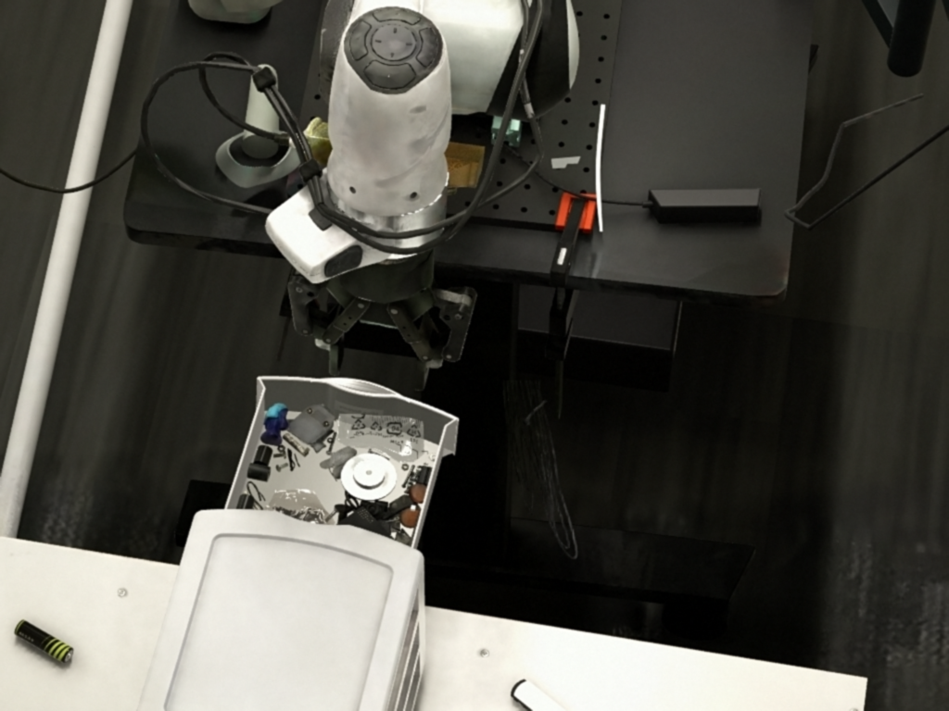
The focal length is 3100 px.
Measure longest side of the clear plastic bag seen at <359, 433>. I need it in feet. 0.2
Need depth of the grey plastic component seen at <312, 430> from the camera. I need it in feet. 8.1
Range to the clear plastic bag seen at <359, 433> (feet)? 8.1
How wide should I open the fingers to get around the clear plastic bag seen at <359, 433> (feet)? 0.1
